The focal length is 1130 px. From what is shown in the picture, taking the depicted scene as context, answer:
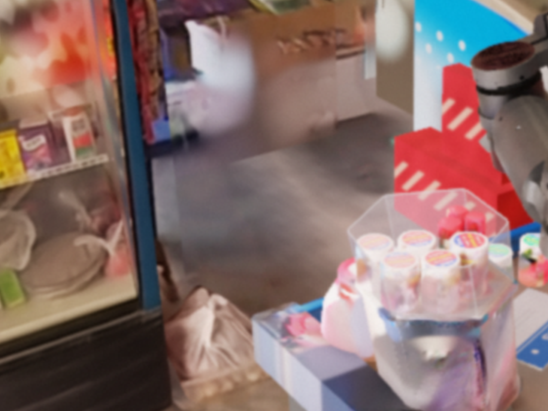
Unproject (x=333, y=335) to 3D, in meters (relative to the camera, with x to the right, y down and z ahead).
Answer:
(0.090, 0.196, 1.694)

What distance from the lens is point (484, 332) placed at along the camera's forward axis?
1.475 meters

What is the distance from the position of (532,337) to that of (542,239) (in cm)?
76.3

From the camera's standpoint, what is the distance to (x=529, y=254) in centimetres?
184.1

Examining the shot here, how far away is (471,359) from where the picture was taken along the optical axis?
1.485 metres

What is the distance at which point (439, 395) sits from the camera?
1527 millimetres

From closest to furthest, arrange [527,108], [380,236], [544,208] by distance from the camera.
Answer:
[544,208] → [527,108] → [380,236]

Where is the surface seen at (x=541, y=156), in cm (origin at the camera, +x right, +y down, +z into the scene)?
(25.9, -4.8, 107.8)

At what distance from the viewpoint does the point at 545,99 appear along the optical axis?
48.93 inches

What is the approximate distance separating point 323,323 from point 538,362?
0.330 m

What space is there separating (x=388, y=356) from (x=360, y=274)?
0.130 m

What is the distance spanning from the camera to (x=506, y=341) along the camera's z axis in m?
1.544

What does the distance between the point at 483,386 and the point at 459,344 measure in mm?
85

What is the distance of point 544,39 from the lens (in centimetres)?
124.3

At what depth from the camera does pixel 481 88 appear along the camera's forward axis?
124.6cm

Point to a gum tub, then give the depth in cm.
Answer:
(447, 259), 143.9 cm

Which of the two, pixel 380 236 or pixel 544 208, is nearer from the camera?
pixel 544 208
